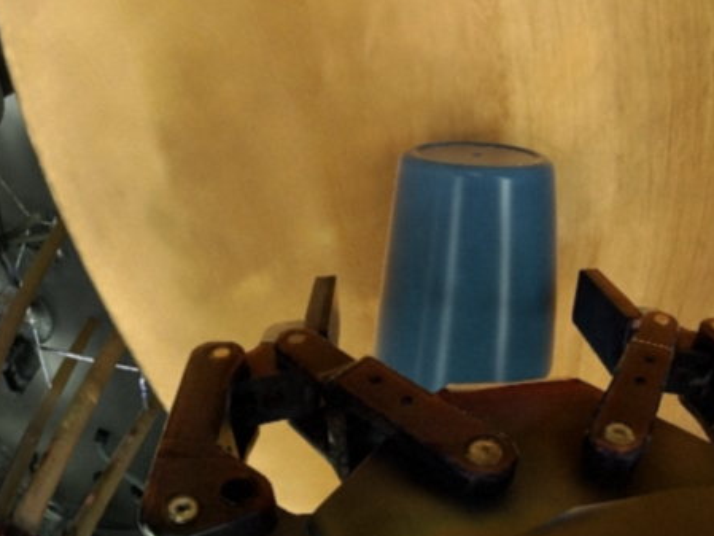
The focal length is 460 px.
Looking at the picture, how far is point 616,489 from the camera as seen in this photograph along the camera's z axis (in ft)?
0.211

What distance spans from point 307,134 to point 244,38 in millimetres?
48

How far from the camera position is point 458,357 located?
0.152 metres

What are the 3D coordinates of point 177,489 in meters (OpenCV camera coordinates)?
(-0.031, 0.038, 0.068)

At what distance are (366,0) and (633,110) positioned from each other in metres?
0.126

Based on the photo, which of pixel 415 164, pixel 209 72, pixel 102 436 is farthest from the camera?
pixel 102 436

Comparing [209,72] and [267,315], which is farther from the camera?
[267,315]

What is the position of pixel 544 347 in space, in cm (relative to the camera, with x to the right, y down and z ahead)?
(6.9, 3.0, 15.9)

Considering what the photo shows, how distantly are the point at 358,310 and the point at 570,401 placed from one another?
149 millimetres

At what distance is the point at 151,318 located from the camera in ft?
0.777

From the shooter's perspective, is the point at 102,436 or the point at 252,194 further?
the point at 102,436

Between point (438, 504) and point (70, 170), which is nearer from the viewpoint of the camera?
point (438, 504)

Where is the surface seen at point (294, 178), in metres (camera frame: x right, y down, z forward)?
(-0.027, -0.038, 0.194)

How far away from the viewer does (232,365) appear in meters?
0.104

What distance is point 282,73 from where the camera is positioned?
170 mm

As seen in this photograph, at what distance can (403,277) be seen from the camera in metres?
0.158

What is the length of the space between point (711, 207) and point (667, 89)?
7.6cm

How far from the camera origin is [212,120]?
180mm

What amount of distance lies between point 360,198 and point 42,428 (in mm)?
1025

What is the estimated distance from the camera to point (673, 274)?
21.8 centimetres

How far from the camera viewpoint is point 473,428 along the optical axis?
7.6 centimetres

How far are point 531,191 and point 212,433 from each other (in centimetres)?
11.4

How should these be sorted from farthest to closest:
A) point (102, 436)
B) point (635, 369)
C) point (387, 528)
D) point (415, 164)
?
point (102, 436) > point (415, 164) > point (635, 369) > point (387, 528)
